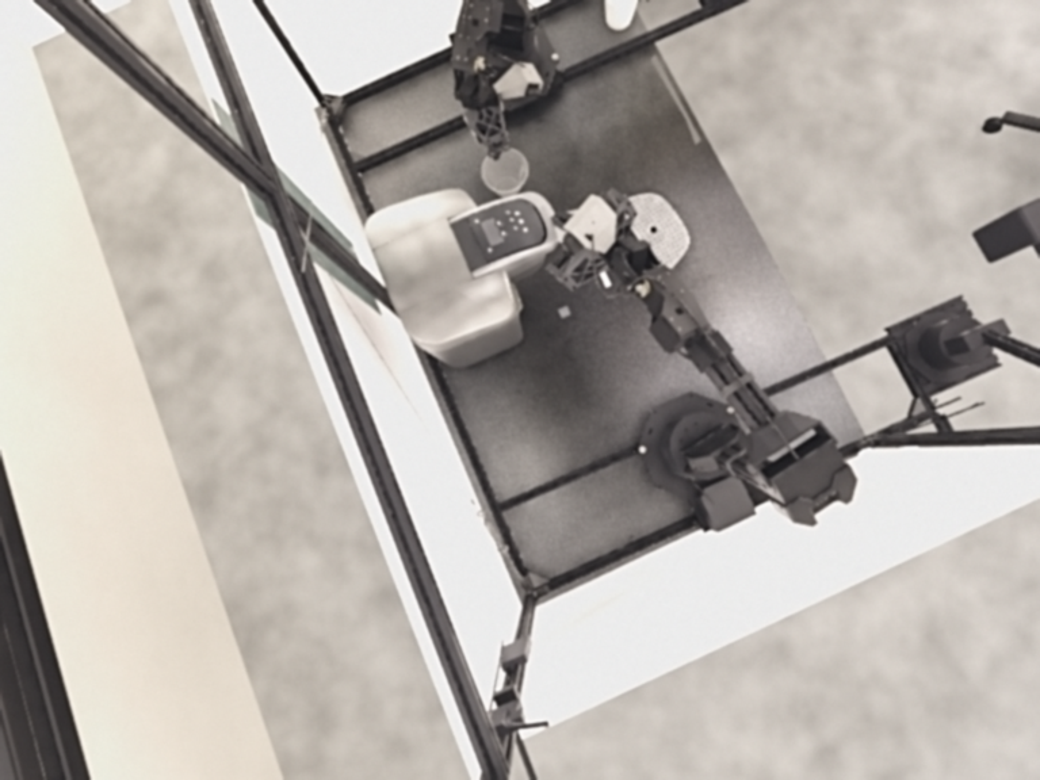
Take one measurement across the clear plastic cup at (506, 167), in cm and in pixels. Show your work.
Physical size ~ 9.7 cm
Opposite edges: (491, 189), (518, 153)
Size in the image = sqrt((518 - 491)**2 + (189 - 153)**2) = 45 px
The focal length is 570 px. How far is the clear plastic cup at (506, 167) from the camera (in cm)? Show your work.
Distance from the camera = focal length * physical size / size in the image = 570 * 9.7 / 45 = 122.9 cm
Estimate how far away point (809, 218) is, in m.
1.947
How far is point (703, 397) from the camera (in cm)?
113.0
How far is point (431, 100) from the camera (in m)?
1.290
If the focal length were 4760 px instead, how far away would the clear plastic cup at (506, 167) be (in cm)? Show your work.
Distance from the camera = focal length * physical size / size in the image = 4760 * 9.7 / 45 = 1026.0 cm
